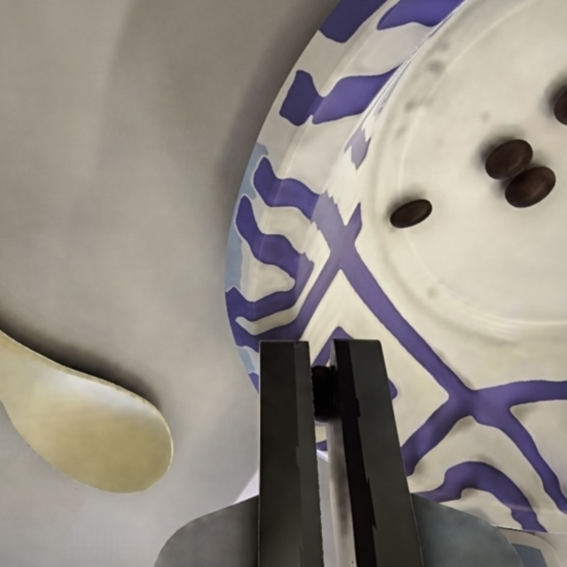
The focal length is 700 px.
Input: Does the cream utensil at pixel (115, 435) appear on the left or right relative to the tool tip?
Output: left
Input: Does the bean at pixel (503, 156) appear on the left or right relative to the tool tip?
Output: right
Input: Approach-axis distance from fingertips to the bean at pixel (503, 156), please. I need it in centimetres. Roughly is fine.
Output: approximately 4 cm
Input: Still short of the cream utensil after the jaws advance 6 cm straight ahead? Write 1 for yes and 0 for no.
Output: 0
